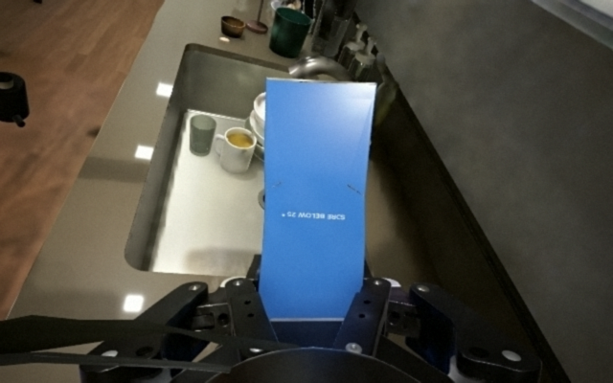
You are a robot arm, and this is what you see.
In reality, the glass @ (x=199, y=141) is 6.2cm wide.
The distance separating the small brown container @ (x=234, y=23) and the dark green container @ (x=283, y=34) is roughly 17.6cm.
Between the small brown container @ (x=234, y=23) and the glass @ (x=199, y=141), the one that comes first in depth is the glass.
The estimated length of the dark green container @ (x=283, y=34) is 15.4cm.
